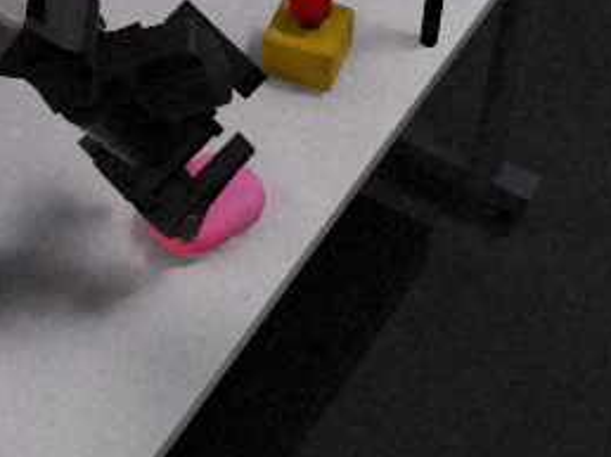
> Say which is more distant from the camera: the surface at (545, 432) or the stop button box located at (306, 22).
The surface at (545, 432)
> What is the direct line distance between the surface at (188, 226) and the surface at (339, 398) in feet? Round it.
3 feet
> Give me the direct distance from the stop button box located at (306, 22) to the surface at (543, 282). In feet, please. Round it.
3 feet
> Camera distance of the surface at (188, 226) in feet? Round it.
4 feet
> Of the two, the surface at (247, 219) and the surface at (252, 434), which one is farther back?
The surface at (252, 434)
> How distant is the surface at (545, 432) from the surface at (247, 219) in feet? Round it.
3 feet
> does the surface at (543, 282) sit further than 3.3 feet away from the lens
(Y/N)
Y
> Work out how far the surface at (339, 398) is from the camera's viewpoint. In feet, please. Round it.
7 feet
